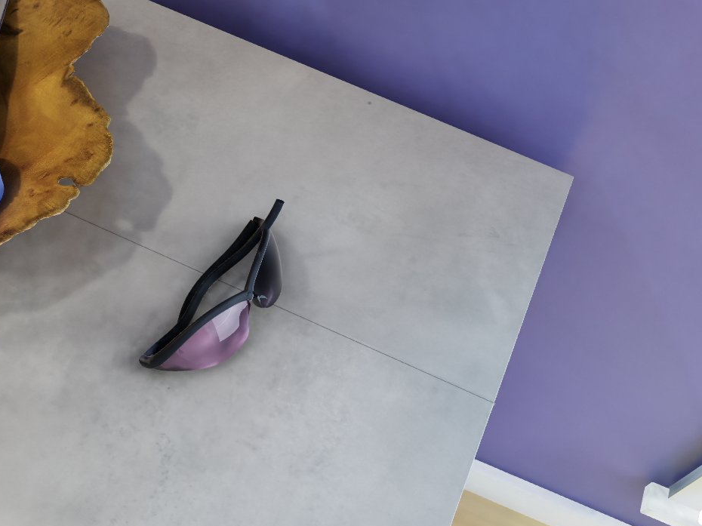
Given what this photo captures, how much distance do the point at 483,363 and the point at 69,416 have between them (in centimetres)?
27.9

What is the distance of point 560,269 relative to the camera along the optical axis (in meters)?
0.870

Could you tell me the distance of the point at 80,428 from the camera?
0.545m

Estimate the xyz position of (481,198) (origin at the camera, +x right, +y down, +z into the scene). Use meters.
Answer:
(0.103, -0.050, 0.691)

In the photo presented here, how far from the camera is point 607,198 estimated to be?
77.0 cm

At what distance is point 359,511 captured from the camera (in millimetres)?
544

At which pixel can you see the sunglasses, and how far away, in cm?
[173,349], 55.3 cm

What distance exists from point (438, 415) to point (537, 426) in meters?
0.597

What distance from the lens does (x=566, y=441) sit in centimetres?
114.5

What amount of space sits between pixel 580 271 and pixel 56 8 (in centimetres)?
53.0

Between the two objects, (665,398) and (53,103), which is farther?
(665,398)

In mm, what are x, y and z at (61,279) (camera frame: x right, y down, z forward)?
(-199, 11, 598)

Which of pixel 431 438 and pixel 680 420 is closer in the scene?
pixel 431 438

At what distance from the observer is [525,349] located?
1009 millimetres

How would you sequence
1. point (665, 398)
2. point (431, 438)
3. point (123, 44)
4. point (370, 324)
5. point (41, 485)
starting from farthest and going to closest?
point (665, 398), point (123, 44), point (370, 324), point (431, 438), point (41, 485)

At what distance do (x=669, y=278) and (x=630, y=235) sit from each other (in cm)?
6.6

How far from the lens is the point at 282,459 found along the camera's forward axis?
0.554m

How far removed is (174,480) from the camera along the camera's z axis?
0.537 metres
